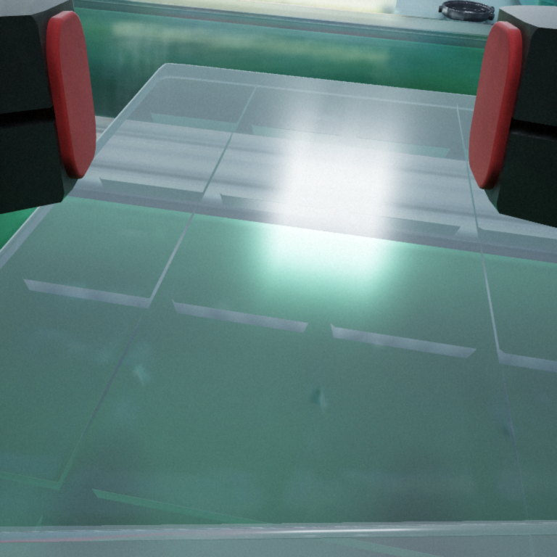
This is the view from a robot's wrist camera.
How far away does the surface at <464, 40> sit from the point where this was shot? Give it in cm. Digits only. 49.2
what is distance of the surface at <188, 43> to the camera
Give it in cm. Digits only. 46.8
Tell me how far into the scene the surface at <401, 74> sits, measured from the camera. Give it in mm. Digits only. 435
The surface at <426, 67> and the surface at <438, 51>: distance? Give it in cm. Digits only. 4.5
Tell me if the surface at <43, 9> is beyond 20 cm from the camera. No
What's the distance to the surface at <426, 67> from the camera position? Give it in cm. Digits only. 44.9
